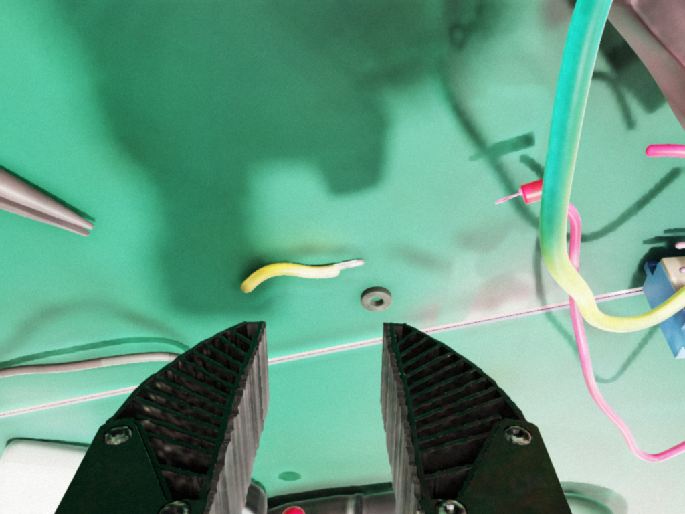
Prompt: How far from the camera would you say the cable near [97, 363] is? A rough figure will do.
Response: approx. 32 cm

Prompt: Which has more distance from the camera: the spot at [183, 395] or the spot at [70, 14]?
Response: the spot at [70, 14]

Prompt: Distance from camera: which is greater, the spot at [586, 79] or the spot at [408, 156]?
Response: the spot at [408, 156]

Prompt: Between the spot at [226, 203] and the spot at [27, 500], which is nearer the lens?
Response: the spot at [226, 203]

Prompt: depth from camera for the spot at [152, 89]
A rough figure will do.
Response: approx. 22 cm

